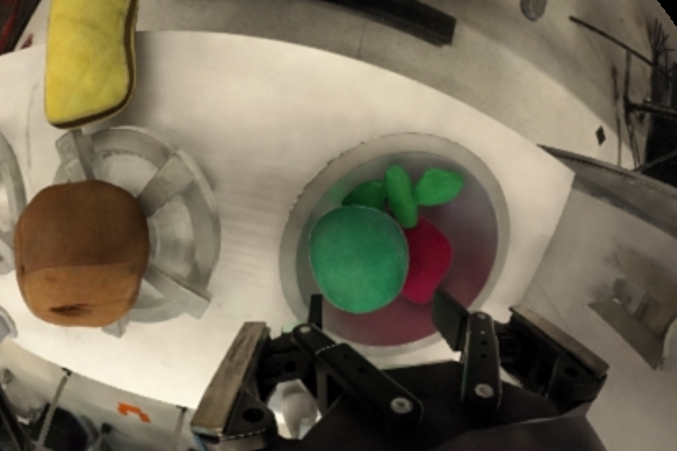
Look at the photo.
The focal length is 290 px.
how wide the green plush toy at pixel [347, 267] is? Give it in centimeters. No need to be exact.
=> Looks like 6 cm.
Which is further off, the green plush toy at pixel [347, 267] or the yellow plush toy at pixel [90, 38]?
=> The farther one is the green plush toy.
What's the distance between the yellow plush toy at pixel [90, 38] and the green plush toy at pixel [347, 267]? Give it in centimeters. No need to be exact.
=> About 18 cm apart.
